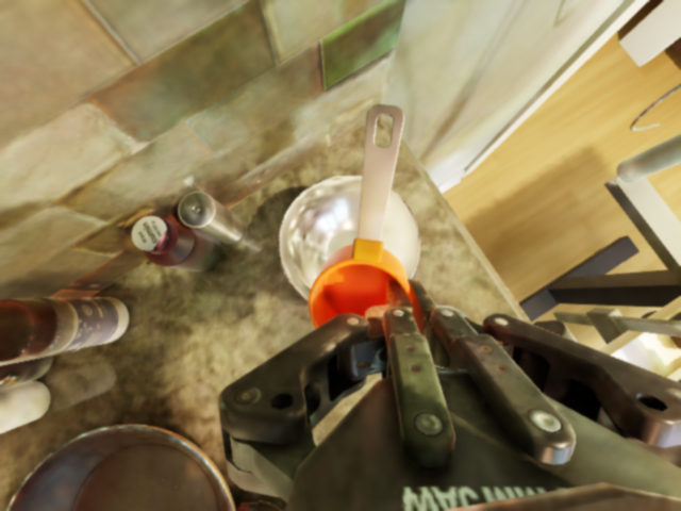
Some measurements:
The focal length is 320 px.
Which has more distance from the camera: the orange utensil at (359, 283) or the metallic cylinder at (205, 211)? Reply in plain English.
The metallic cylinder is further away.
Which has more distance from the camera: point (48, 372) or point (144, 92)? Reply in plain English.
Point (48, 372) is further away.
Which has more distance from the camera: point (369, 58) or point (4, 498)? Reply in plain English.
Point (4, 498) is further away.
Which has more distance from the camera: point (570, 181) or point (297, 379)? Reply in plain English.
Point (570, 181) is further away.
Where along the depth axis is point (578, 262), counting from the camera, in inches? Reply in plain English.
49.1 in or so.
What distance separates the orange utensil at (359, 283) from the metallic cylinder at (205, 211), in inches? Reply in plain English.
That's roughly 5.9 in.
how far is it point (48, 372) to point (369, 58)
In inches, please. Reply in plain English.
The distance is about 16.6 in.
